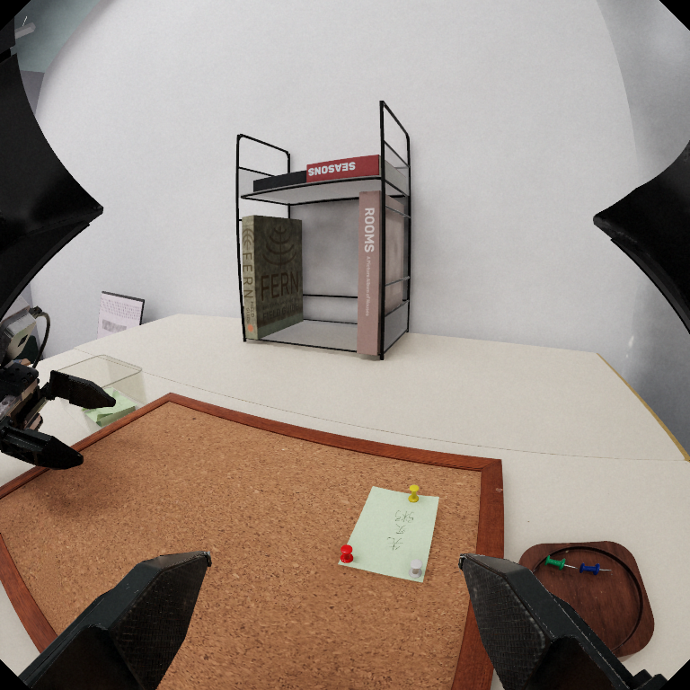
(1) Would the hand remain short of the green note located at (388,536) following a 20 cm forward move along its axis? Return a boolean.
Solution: False
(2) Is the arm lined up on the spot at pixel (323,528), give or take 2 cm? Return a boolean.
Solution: False
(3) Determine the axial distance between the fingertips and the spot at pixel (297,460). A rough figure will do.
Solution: About 18 cm
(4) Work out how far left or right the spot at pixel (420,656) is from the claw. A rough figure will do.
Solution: 4 cm to the right
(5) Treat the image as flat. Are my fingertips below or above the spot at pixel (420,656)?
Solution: Above
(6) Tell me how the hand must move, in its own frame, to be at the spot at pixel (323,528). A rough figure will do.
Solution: 1 cm to the left; 5 cm down; 11 cm forward
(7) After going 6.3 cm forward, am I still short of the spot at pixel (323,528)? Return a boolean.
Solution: True
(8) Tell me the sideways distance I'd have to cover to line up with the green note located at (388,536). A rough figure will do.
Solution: 3 cm to the right
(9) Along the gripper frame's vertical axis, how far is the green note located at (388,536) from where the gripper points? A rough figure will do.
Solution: 5 cm down
